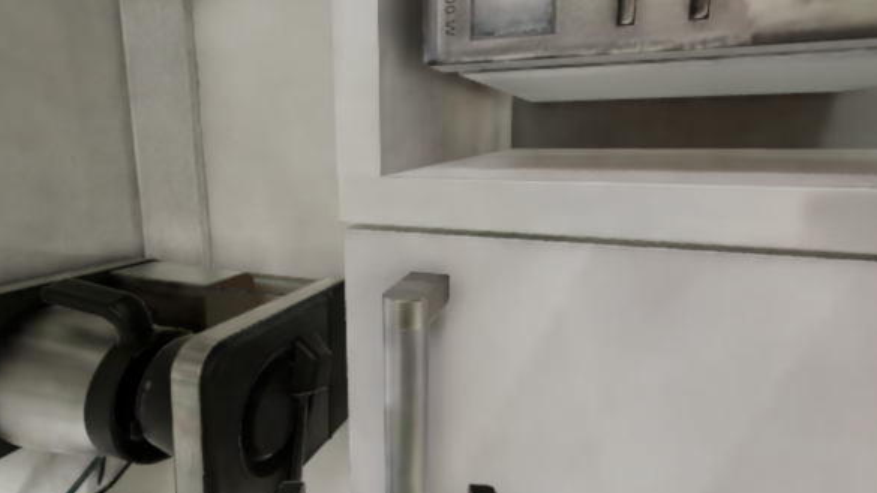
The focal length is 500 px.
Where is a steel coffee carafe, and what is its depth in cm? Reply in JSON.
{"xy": [84, 369], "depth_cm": 46.6}
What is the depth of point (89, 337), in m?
0.49
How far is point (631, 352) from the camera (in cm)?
17.0
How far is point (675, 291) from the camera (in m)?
0.16
